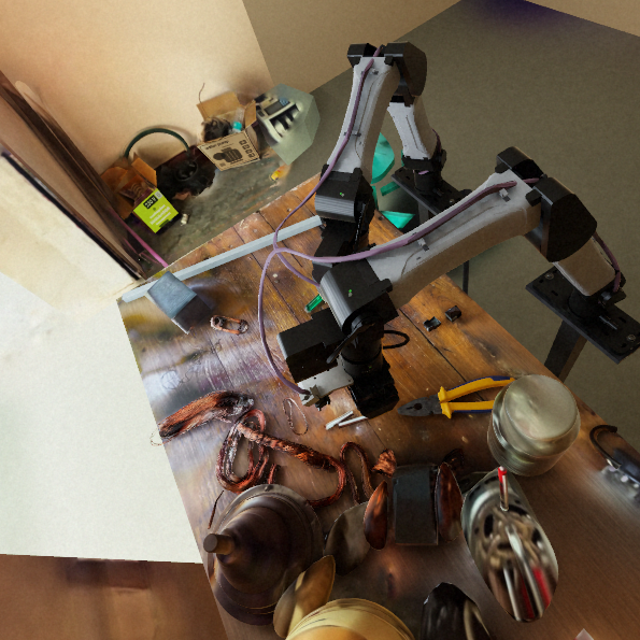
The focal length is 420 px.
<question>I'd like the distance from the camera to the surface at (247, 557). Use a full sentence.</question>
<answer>In camera coordinates, the surface at (247, 557) has a depth of 23.4in.</answer>
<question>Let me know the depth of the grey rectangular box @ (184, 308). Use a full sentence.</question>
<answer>The image puts the grey rectangular box @ (184, 308) at a depth of 38.2in.</answer>
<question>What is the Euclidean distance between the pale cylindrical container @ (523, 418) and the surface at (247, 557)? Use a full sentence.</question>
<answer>The Euclidean distance from the pale cylindrical container @ (523, 418) to the surface at (247, 557) measures 16.5in.</answer>
